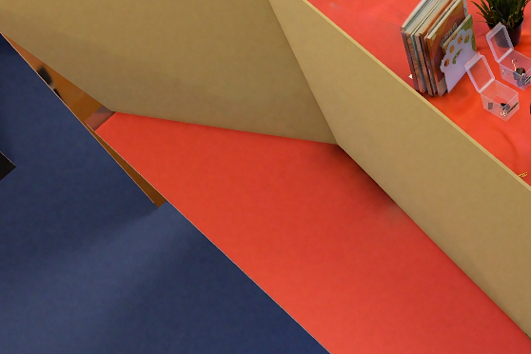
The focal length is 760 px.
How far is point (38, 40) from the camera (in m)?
1.864
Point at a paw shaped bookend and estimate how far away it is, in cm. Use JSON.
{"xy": [462, 59], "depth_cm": 188.2}
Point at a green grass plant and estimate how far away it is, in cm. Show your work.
Position in the image: (508, 2)
Edges: (471, 1), (524, 16)
Span in pixels = √((524 − 471)² + (16 − 1)²) = 55 px
True span ≈ 13.7 cm
Depth = focal length × true span ÷ span in pixels = 760 × 13.7 ÷ 55 = 189.3 cm
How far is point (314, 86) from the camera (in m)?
1.689
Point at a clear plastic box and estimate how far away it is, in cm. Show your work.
Position in the image: (501, 52)
Edges: (487, 33), (530, 83)
Span in pixels = √((530 − 487)² + (83 − 33)²) = 66 px
True span ≈ 16.6 cm
Depth = focal length × true span ÷ span in pixels = 760 × 16.6 ÷ 66 = 191.2 cm
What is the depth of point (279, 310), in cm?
257.4
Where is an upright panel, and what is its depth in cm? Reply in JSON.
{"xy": [469, 199], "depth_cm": 124.2}
